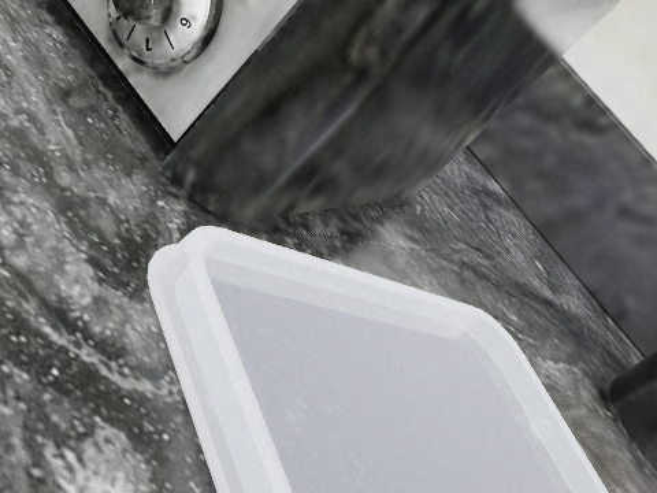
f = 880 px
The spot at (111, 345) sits 261 millimetres from the camera.
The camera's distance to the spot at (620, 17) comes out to 667 millimetres.
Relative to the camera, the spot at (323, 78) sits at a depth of 321 millimetres.
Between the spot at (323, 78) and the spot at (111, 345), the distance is 125 millimetres.
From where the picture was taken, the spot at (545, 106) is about 675 millimetres away.
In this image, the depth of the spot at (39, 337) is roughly 243 millimetres.
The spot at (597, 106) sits 657 millimetres from the camera.
